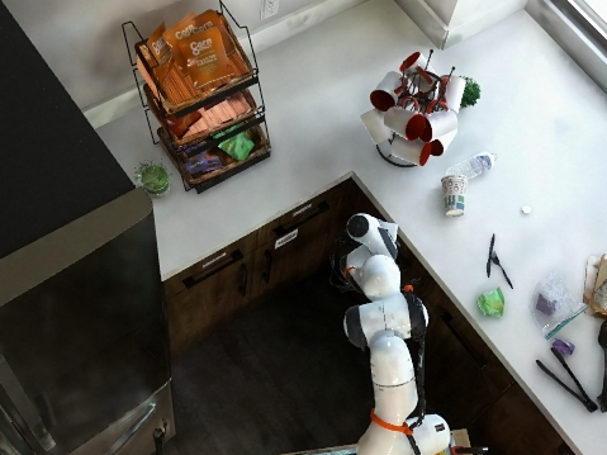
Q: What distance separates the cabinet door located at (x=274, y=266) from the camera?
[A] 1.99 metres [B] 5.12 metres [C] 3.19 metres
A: C
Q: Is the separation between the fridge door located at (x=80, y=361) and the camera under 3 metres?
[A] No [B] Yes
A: B
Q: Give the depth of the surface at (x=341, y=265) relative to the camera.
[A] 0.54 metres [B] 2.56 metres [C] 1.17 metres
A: B
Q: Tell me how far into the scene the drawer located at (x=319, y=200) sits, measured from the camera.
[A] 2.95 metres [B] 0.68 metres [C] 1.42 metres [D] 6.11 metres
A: A
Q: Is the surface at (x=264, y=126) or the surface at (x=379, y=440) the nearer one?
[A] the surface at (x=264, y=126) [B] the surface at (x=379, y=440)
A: B
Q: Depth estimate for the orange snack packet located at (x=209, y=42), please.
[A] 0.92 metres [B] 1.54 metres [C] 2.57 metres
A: C
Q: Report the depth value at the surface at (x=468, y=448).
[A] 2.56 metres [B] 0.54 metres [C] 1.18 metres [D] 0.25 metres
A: A
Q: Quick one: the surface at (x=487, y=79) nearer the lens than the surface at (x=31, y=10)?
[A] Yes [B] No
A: B
